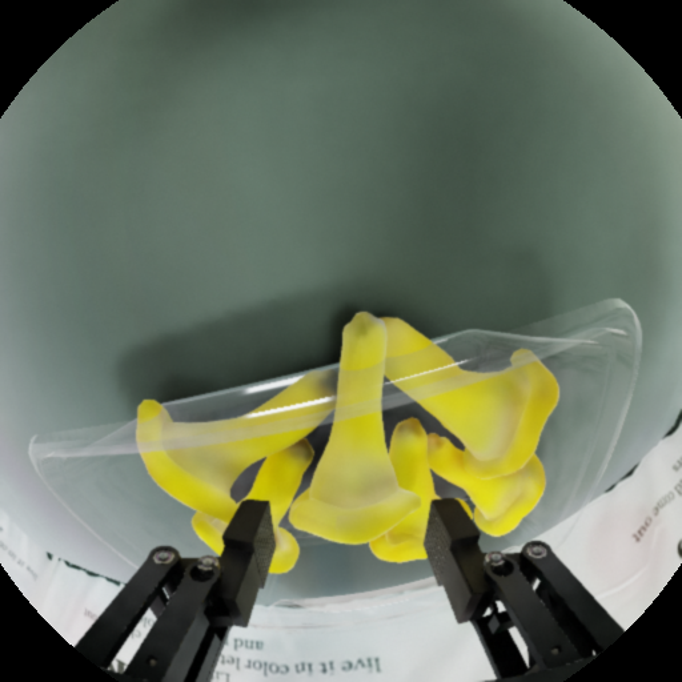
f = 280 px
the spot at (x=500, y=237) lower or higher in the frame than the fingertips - higher
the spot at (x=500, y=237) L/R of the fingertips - right
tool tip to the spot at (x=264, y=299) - 6.9 cm
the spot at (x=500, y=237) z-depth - 7.0 cm
